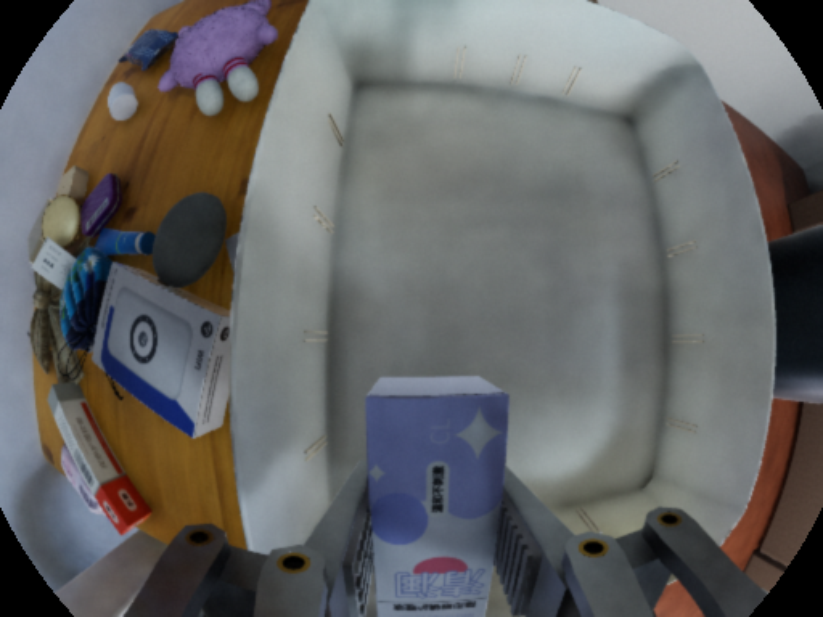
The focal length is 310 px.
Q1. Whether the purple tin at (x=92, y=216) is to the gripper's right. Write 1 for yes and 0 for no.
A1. 0

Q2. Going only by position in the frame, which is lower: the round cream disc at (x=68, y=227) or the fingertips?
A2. The fingertips are lower in the frame.

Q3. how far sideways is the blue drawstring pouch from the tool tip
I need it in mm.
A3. About 257mm left, I think.

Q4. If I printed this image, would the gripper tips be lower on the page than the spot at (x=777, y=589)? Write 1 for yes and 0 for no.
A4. 0.

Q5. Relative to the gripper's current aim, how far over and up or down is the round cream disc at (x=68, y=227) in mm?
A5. The move is 324mm left and 144mm up.

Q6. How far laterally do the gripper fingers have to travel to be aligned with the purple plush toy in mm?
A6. 152mm left or so.

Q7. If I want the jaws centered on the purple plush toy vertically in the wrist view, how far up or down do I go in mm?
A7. Approximately 272mm up.

